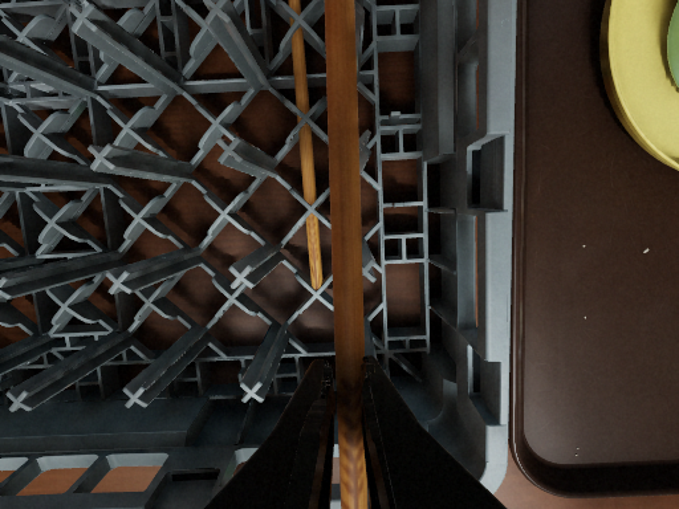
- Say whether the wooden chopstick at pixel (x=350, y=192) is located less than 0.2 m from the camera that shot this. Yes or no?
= yes
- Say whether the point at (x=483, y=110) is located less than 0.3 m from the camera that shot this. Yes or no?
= yes
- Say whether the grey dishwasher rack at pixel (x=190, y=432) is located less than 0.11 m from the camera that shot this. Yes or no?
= no
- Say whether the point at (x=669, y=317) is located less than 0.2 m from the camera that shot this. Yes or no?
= no
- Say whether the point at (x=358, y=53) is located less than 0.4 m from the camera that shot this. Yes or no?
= yes
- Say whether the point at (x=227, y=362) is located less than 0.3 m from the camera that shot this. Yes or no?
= yes
